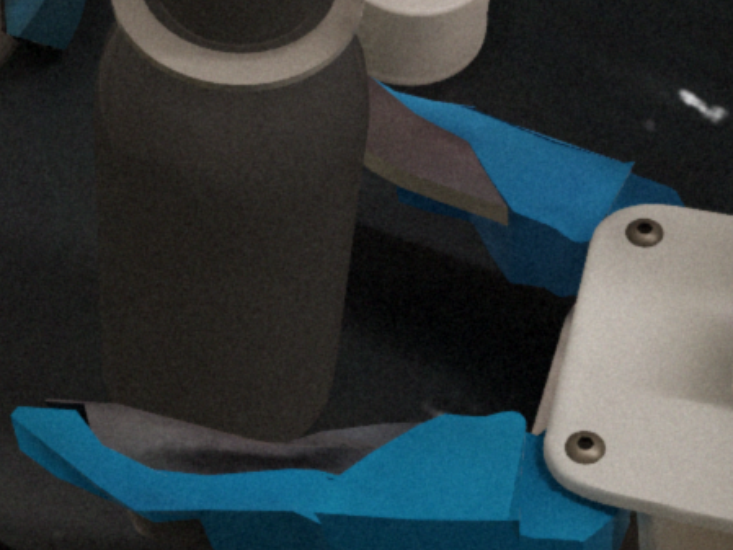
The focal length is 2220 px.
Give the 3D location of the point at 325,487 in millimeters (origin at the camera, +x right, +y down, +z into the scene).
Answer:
(-8, 39, 411)

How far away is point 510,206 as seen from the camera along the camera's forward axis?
1.497 ft

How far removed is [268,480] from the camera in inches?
16.23

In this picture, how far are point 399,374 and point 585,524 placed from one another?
0.098m

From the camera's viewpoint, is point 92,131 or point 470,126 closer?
point 470,126

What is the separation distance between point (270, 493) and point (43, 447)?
45 mm

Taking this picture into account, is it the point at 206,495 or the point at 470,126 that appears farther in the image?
the point at 470,126

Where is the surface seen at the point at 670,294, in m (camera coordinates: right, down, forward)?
(0.060, 0.004, 0.438)

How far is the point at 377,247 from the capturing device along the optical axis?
520 mm

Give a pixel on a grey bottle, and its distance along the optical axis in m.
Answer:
[193,301], 0.428 m

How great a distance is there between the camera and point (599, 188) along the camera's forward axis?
1.504ft

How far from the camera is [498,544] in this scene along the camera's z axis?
1.349 ft

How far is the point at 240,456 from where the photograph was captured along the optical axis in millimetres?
420

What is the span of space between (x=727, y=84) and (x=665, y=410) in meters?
0.157

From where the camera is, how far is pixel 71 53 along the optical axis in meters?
0.544

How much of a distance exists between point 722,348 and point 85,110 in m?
0.181

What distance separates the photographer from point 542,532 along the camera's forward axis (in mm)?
411

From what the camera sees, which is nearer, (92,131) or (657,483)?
(657,483)
